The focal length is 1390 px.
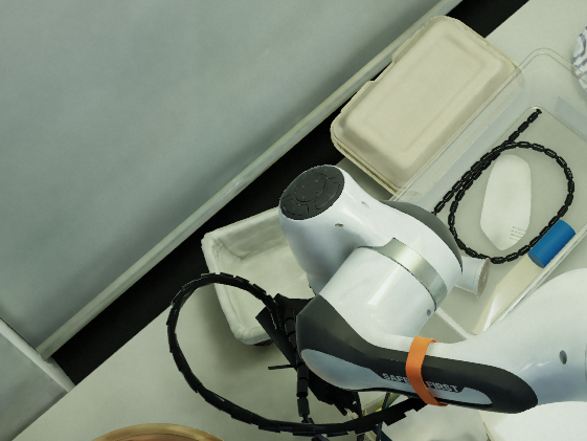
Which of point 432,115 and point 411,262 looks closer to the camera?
point 411,262

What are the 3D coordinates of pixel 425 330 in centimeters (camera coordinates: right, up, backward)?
(16.5, -13.8, -173.7)

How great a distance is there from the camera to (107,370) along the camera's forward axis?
1.77 metres

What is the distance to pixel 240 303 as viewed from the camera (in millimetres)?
1769

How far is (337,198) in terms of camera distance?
129.4 centimetres

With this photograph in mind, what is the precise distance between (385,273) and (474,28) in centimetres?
90.5

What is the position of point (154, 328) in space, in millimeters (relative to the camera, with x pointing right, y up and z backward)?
(-179, -138, -1783)

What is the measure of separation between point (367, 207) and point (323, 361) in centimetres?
15.2

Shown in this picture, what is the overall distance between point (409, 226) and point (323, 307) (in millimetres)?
112

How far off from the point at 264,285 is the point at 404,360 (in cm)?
59.6

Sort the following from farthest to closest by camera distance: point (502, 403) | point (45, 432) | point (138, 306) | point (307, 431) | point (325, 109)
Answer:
point (138, 306), point (325, 109), point (45, 432), point (307, 431), point (502, 403)

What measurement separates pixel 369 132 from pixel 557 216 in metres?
0.26

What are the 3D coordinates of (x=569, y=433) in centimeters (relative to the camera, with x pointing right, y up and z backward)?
(33.3, -25.6, -167.0)

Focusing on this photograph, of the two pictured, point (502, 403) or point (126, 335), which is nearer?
point (502, 403)

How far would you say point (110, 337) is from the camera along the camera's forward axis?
1.98 metres

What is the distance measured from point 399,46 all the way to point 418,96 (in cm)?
14.4

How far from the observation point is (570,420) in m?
1.68

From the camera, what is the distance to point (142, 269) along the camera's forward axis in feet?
5.99

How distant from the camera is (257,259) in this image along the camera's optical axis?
178.9cm

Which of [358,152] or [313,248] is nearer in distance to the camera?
[313,248]

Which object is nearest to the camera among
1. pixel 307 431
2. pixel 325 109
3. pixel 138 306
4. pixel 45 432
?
pixel 307 431

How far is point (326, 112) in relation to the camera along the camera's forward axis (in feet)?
6.16

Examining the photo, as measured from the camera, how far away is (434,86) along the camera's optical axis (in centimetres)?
177.1
